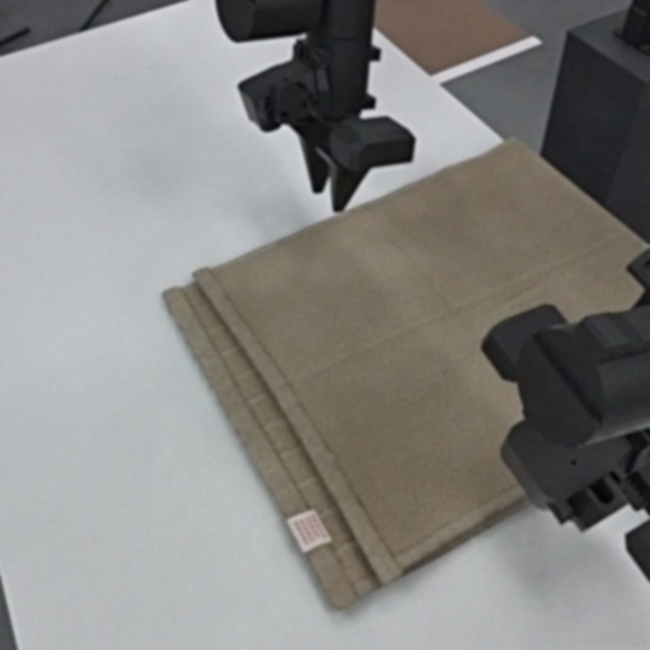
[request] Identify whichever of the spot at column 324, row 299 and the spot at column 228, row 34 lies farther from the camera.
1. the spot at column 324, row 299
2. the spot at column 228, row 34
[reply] 1.
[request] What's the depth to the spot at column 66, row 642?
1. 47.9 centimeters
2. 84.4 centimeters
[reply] 1.
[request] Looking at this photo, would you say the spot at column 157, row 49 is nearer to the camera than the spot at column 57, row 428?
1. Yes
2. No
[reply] 2.
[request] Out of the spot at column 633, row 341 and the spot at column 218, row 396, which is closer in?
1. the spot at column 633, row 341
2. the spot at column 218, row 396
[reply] 1.
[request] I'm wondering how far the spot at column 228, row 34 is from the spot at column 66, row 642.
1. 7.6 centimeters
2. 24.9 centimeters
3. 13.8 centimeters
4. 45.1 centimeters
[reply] 4.
